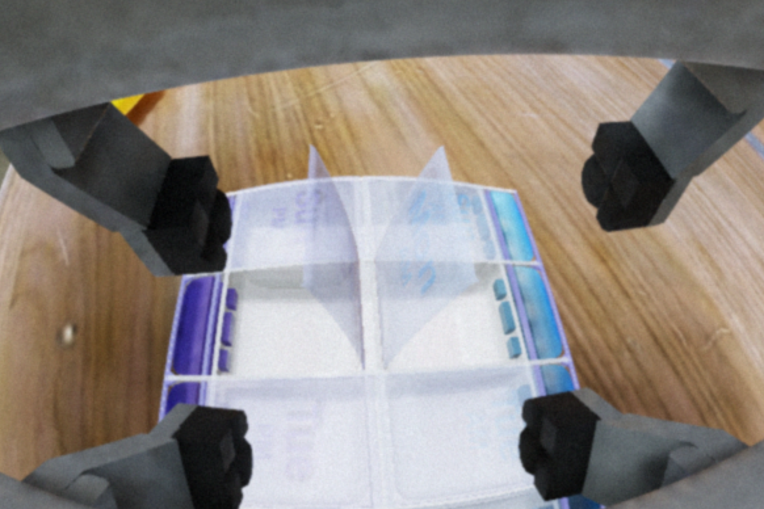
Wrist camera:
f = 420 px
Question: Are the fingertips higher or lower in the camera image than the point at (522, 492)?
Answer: Higher.

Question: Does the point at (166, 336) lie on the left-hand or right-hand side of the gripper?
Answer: Left.

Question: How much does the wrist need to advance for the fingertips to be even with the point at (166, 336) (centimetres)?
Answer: Around 4.1 centimeters.

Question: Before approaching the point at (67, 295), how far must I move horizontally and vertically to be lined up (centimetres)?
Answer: Left: 11.6 centimeters, up: 1.5 centimeters.

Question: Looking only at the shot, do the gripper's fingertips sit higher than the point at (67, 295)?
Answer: No.

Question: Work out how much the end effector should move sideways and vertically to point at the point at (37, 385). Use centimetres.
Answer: Left: 11.7 centimeters, down: 1.2 centimeters.

